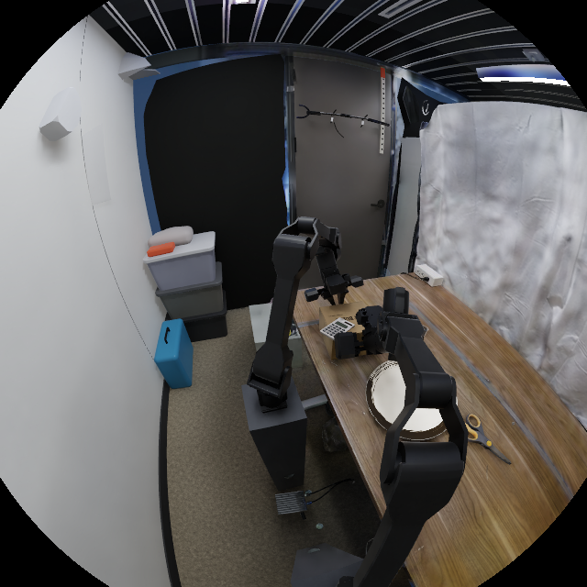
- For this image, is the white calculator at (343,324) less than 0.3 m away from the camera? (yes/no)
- No
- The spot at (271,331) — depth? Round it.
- About 0.5 m from the camera.
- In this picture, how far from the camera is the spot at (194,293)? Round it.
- About 1.7 m from the camera.
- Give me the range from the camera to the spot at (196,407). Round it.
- 1.4 m.
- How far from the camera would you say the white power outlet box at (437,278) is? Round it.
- It's 1.0 m away.
